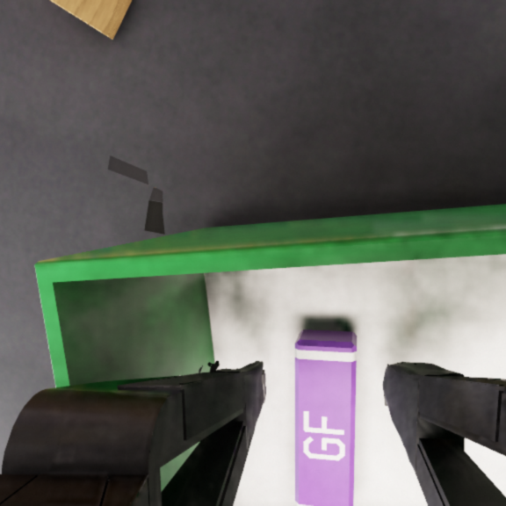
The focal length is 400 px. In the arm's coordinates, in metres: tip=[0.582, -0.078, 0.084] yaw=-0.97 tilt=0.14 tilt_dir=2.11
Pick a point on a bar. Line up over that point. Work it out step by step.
Bar: at (321, 364)
Going straight down, the gripper lands at: (327, 371)
Error right in the image: about -0.002 m
Error up in the image: about 0.003 m
Image right, in the arm's axes = (cos(yaw), sin(yaw)) = (cos(-0.97), sin(-0.97)) = (0.565, -0.825)
Image up, in the arm's axes = (-sin(yaw), cos(yaw)) = (0.825, 0.565)
Move = error right * image right + error up * image up = -0.002 * (0.565, -0.825) + 0.003 * (0.825, 0.565) = (0.001, 0.003) m
Target = tip + move = (0.582, -0.078) + (0.001, 0.003) = (0.583, -0.075) m
Distance to move = sqrt(0.001^2 + 0.003^2) = 0.003 m
Lined up already (within 0.02 m)? 0.003 < 0.02, so yes
